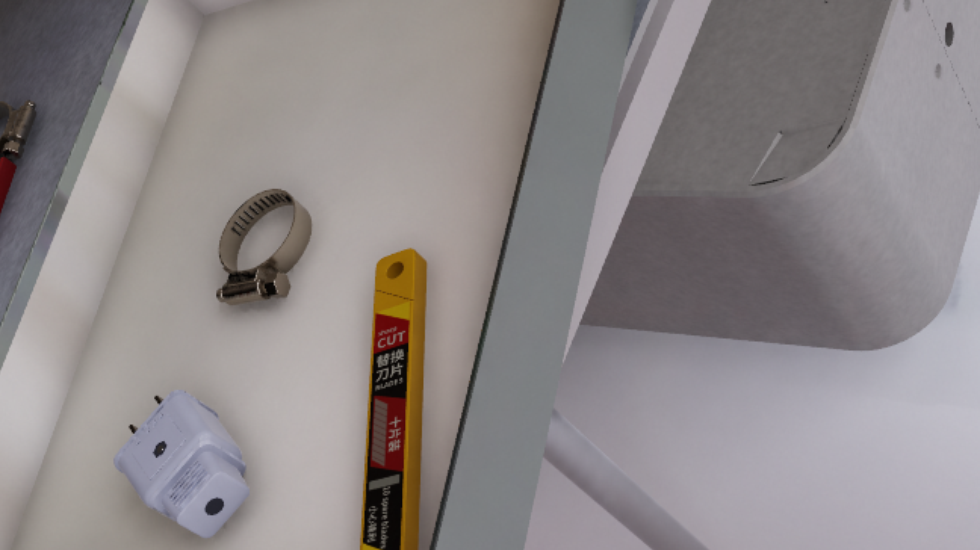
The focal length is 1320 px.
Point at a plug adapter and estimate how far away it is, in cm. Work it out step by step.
Pixel: (194, 452)
Edges: (148, 506), (220, 424)
Size in the image = √((220 - 148)² + (506 - 424)²) = 109 px
Actual size ≈ 3.6 cm
Depth = focal length × actual size / size in the image = 1320 × 3.6 / 109 = 43.6 cm
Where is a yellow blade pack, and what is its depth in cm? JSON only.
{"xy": [389, 503], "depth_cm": 36.8}
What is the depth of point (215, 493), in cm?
40.0
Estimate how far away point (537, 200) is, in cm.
36.2
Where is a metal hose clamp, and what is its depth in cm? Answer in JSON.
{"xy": [11, 141], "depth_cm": 60.5}
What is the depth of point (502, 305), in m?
0.345
